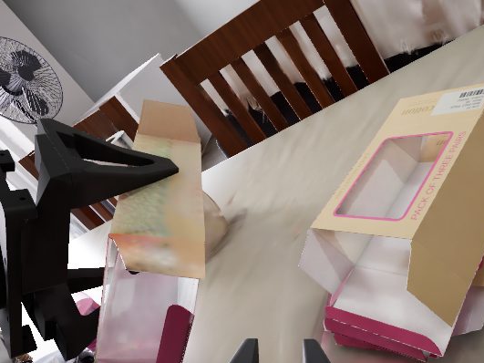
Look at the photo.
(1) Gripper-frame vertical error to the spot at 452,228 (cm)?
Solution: 5.0 cm down
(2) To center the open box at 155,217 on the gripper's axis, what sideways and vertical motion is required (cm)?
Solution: 6.8 cm left, 2.3 cm down
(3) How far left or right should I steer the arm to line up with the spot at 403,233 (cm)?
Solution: 7.6 cm right
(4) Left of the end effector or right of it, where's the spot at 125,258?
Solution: left
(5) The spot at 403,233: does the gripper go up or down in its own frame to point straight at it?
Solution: down
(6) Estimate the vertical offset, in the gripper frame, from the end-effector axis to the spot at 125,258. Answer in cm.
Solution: 2.3 cm down
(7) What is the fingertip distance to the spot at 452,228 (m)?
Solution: 0.200 m
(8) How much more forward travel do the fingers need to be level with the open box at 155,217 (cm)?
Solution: 12.0 cm
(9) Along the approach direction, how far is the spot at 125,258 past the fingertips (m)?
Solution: 0.079 m
